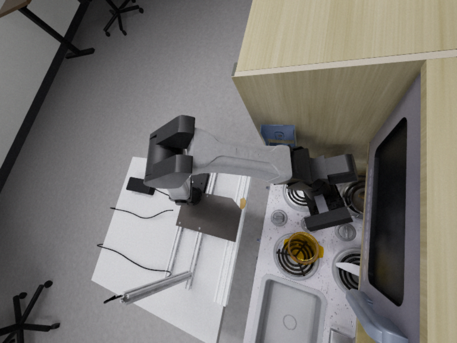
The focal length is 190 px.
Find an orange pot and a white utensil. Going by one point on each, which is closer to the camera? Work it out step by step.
Orange pot: pixel (296, 243), depth ≈ 58.1 cm
White utensil: pixel (345, 265), depth ≈ 52.3 cm
Depths: 52.3 < 58.1
Closer to the camera: white utensil
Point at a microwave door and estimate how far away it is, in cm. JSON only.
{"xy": [383, 313], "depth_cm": 23.2}
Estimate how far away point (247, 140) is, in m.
1.45
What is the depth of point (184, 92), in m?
1.84
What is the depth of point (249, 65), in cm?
28.7
